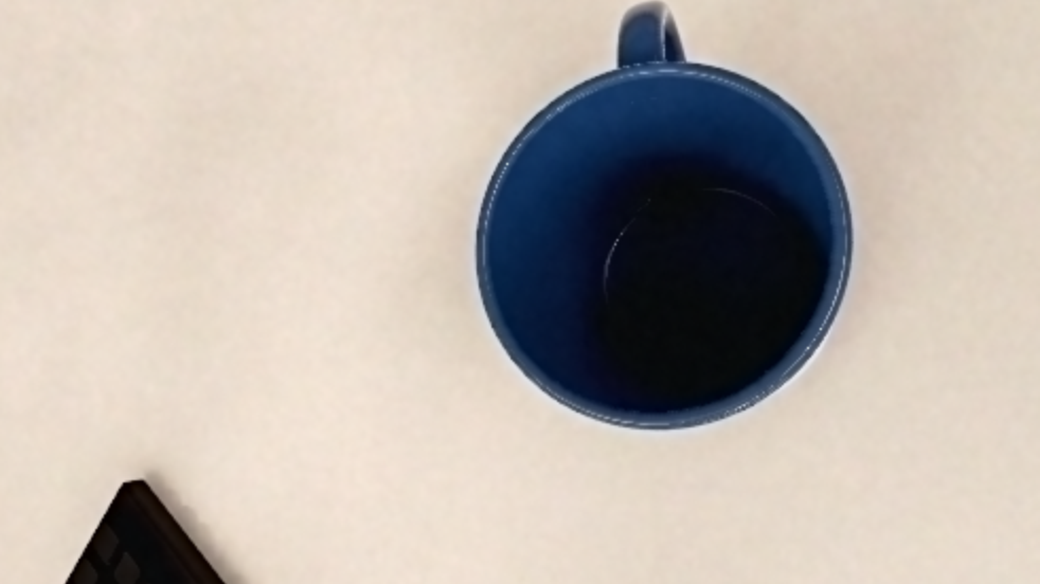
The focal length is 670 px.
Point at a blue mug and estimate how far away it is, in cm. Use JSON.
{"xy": [664, 259], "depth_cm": 22.8}
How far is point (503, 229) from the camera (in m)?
0.166
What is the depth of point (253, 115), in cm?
33.5
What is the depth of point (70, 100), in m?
0.403
